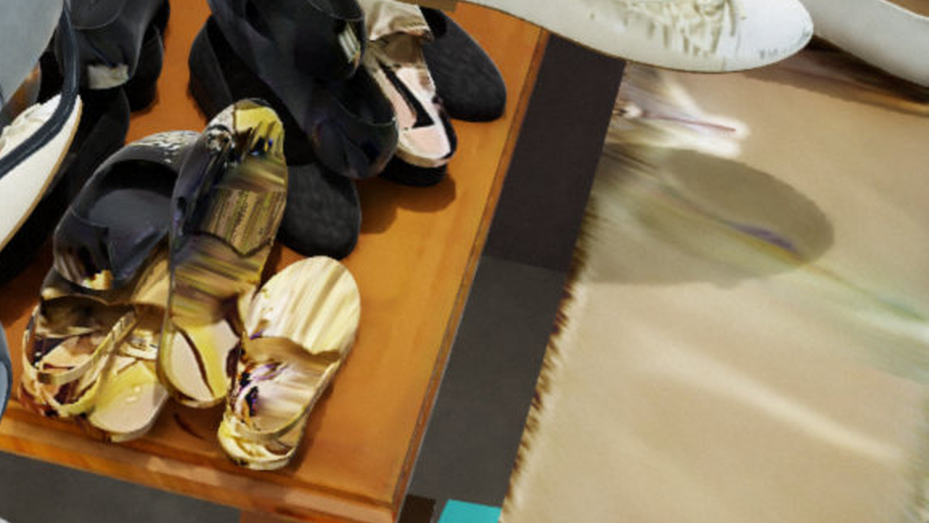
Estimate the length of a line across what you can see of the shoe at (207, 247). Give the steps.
Real size: about 7.4 cm
Edges: (169, 236), (263, 263)
Size in pixels = sqrt((263 - 169)^2 + (263 - 236)^2) = 98 px
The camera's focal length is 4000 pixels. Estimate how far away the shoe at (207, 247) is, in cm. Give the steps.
Depth = focal length * real size / size in pixels = 4000 * 7.4 / 98 = 302.0 cm
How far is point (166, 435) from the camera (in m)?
2.780
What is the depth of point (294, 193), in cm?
294.8
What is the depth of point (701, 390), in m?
2.058
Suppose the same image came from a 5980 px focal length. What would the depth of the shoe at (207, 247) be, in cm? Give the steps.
Depth = focal length * real size / size in pixels = 5980 * 7.4 / 98 = 451.6 cm
